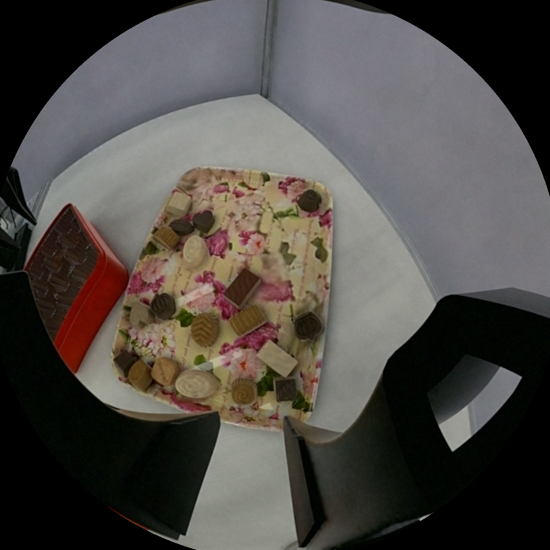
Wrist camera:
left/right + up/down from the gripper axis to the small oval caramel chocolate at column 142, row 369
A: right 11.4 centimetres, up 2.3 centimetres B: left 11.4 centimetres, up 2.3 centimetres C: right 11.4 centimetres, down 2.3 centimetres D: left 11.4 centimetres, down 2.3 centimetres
D
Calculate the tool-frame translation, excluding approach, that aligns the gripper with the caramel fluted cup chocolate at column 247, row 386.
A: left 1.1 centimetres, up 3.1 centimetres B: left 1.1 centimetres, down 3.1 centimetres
B
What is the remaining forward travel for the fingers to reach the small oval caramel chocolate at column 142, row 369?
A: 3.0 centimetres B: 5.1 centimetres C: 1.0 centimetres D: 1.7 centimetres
B
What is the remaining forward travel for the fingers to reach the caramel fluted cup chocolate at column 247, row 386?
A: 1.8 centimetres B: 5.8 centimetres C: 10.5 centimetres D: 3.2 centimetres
B
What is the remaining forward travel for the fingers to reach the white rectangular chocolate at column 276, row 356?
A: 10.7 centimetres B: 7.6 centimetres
B
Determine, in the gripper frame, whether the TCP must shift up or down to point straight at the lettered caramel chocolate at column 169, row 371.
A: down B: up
A
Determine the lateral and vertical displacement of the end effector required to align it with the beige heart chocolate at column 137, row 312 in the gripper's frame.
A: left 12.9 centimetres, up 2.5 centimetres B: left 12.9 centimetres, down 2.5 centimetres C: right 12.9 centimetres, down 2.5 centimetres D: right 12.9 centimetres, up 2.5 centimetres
A
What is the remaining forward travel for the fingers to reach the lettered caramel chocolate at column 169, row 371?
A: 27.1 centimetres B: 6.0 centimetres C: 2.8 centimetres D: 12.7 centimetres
B
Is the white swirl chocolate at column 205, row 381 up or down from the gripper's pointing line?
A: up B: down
B
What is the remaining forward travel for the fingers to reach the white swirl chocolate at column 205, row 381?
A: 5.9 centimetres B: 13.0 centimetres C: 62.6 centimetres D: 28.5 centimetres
A
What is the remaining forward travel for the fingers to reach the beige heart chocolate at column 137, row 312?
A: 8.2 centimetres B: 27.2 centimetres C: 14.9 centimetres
A
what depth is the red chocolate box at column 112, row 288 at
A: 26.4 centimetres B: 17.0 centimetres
B
